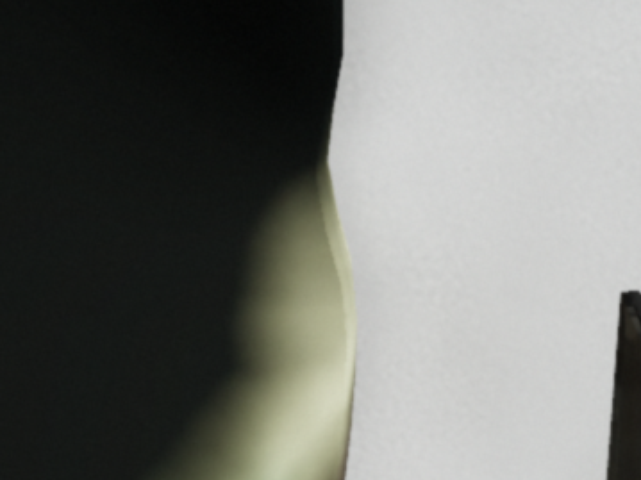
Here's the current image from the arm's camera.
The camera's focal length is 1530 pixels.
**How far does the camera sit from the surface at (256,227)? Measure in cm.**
17.6

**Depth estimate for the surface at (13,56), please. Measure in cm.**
16.7

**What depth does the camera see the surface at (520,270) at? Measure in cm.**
19.1

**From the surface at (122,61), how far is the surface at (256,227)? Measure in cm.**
2.5

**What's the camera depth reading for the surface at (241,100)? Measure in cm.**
17.0

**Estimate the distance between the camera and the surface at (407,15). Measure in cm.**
17.7

